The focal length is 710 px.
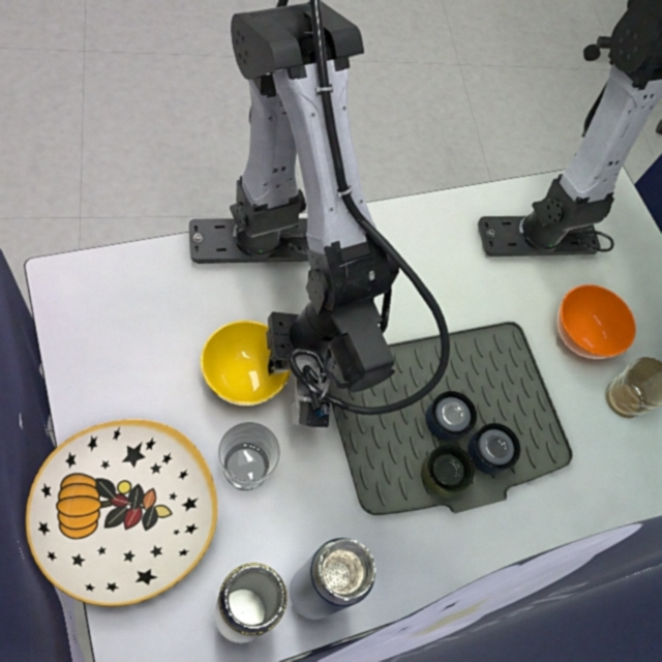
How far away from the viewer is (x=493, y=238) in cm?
112.4

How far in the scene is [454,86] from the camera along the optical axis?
2.323 m

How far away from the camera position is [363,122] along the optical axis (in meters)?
2.188

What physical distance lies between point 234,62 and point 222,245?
1.379 meters

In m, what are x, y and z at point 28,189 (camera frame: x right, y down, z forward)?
(-0.809, -0.377, 1.888)

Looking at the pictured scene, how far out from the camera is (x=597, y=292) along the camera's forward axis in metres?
1.078

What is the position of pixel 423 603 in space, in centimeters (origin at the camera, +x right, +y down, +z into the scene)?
(11.5, 34.0, 88.1)

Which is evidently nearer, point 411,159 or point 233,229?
point 233,229

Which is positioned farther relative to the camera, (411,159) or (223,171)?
(411,159)

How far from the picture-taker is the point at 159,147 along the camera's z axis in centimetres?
201.9

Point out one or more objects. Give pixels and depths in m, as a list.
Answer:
- cream star plate (145, 514): 0.866 m
- navy thermos (318, 599): 0.703 m
- orange bowl (584, 329): 1.092 m
- navy lid (454, 407): 0.965 m
- amber drinking glass (622, 398): 1.006 m
- glass container (246, 468): 0.909 m

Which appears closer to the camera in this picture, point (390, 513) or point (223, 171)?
point (390, 513)

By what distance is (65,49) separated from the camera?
2.116 meters

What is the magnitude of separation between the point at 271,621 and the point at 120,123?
1724 millimetres

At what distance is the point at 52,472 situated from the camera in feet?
2.808

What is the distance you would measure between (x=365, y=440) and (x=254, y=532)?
0.627 feet

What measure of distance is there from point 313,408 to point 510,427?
335 mm

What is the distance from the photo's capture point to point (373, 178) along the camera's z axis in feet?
6.891
